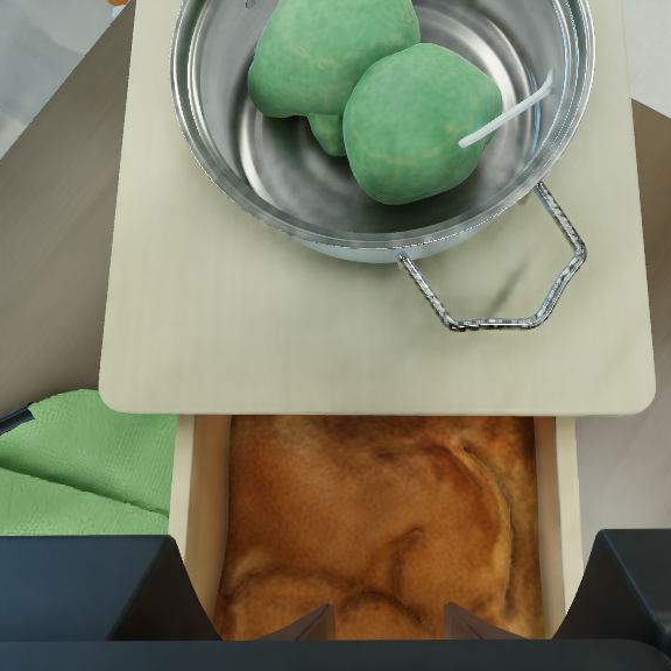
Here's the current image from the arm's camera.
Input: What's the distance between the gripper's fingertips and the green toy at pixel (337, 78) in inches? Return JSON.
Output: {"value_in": 5.5}
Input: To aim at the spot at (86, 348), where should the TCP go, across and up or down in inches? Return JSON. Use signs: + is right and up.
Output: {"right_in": -5.7, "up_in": 0.7}
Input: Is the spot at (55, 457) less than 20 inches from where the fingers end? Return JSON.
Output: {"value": true}
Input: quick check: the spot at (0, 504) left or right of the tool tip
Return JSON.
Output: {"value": "left"}
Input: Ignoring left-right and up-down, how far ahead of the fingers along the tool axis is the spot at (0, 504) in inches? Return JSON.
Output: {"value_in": 3.2}
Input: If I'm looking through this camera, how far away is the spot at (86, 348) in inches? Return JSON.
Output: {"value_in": 10.5}
